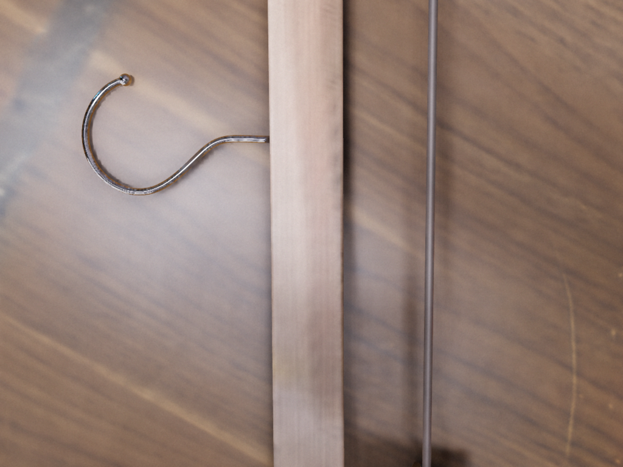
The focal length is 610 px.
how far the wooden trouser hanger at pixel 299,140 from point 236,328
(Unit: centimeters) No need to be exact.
Close to 8 cm.
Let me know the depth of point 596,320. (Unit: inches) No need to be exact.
Depth: 10 in.
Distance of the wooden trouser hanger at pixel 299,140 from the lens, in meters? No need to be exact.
Approximately 0.23 m.
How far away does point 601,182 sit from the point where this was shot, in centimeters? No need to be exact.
24 cm from the camera.
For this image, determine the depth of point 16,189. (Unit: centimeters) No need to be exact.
Approximately 24 cm.
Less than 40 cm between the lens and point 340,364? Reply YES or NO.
YES
